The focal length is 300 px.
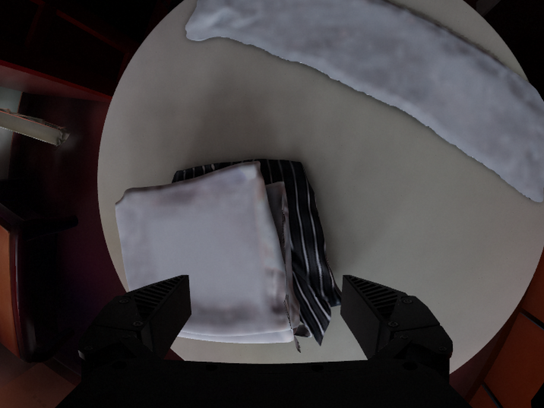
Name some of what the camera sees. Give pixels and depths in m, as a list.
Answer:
- white cloth (286, 17): 0.377 m

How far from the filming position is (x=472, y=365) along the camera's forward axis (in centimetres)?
106.6

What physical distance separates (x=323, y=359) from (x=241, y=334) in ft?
0.589

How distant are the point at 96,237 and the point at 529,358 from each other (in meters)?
2.032

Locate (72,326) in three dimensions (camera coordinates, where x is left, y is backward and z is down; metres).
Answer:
(1.162, -1.347, 0.719)

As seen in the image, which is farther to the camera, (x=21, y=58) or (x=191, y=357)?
(x=21, y=58)

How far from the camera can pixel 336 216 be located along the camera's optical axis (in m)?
0.404

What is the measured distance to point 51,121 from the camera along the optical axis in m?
1.242

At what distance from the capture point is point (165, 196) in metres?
0.345

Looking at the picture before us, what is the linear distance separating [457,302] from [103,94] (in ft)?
4.241

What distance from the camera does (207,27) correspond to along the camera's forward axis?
0.394m

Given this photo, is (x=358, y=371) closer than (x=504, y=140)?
Yes

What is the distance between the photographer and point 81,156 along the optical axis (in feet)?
4.025

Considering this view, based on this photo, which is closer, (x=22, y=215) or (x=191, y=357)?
(x=191, y=357)

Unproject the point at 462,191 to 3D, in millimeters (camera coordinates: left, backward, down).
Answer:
(-282, -375, -18)

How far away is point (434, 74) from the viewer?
0.354 metres

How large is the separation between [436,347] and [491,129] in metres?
0.416

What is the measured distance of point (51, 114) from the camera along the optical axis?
4.063ft
